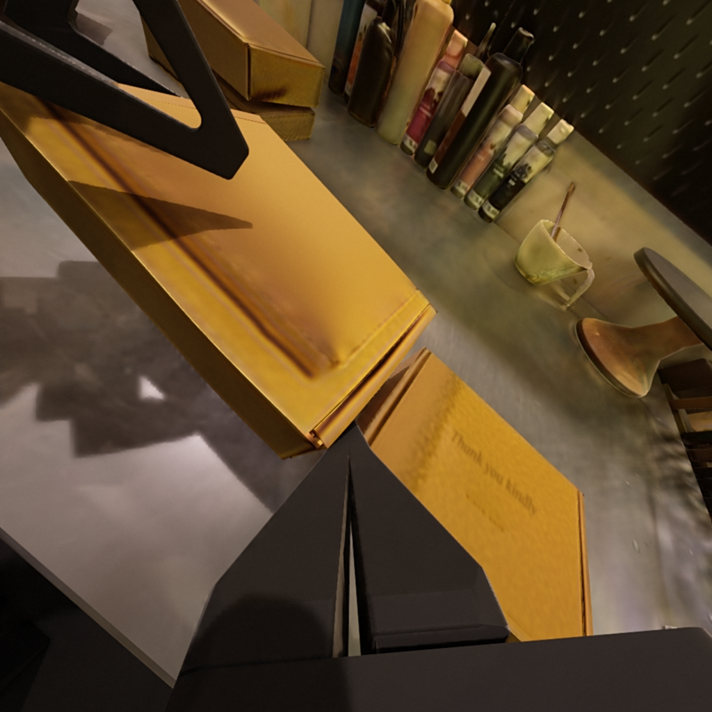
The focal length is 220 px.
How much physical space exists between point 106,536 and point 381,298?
18.6cm

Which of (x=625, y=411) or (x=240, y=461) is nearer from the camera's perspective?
(x=240, y=461)

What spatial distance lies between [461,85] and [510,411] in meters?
0.567

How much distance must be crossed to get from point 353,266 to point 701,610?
507 millimetres

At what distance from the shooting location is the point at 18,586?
1.198ft

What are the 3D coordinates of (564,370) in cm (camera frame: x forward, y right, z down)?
(35.3, 33.2, 2.4)

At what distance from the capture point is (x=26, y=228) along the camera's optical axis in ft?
0.515

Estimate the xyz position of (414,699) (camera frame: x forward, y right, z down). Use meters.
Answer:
(0.025, 0.007, 0.039)

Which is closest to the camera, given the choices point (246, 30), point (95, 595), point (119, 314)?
point (95, 595)

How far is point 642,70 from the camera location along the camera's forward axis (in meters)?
0.323

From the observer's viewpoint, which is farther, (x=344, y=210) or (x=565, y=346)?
(x=565, y=346)

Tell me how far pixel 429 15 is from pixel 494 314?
49.3 cm

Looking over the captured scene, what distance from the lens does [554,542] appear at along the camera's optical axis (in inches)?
6.14

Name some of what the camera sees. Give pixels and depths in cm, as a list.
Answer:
- cream jug (564,259): 38.4 cm
- cake turntable (627,357): 38.4 cm
- cream-yellow bottle (421,46): 38.3 cm
- black cream bottle (510,190): 45.6 cm

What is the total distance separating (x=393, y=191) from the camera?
0.404 meters

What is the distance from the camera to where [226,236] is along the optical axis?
0.093m

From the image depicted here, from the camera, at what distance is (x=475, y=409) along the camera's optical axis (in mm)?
186

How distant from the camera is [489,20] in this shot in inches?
14.36
